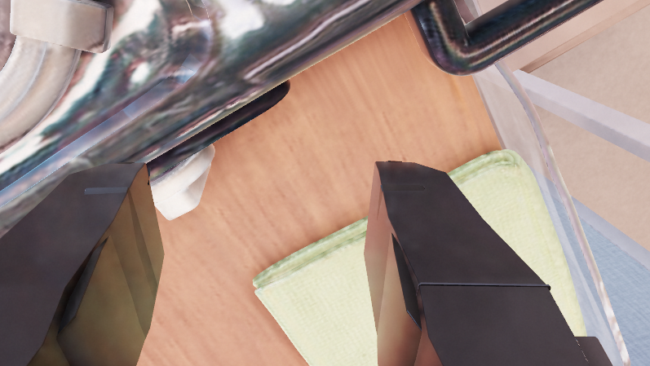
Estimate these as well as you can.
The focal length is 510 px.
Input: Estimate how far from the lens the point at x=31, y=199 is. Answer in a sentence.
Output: Its depth is about 11.5 centimetres.
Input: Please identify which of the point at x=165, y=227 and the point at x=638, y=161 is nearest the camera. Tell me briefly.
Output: The point at x=165, y=227, it seems.
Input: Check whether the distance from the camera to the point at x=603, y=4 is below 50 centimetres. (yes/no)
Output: No
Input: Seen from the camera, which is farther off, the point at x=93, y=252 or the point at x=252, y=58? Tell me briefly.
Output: Looks like the point at x=252, y=58.
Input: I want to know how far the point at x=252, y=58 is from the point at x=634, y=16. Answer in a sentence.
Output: It comes to 106.5 centimetres.
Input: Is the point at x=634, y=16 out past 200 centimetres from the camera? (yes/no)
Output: No
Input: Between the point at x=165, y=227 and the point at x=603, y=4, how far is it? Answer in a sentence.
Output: They're about 78.0 centimetres apart.
